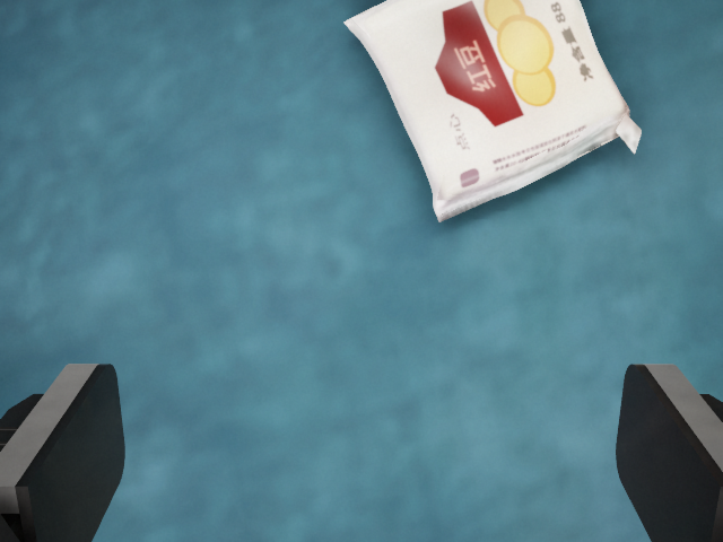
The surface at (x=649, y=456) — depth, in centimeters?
12.5
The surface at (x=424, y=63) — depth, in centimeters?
32.8
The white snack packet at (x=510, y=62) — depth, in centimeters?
32.5
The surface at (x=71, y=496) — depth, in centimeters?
11.6
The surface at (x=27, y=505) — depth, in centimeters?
10.1
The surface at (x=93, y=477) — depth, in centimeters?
12.5
